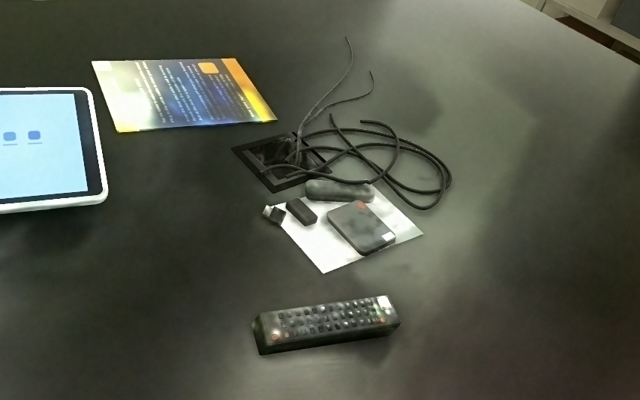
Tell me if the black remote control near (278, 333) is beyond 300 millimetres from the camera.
yes
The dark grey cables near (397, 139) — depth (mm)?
996 millimetres
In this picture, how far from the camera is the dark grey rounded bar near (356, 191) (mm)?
842 millimetres
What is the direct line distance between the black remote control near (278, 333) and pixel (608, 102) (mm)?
1197 millimetres
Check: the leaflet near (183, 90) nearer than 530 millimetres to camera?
no
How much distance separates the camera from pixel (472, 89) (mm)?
1271 millimetres
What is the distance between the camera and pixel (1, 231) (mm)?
649 millimetres
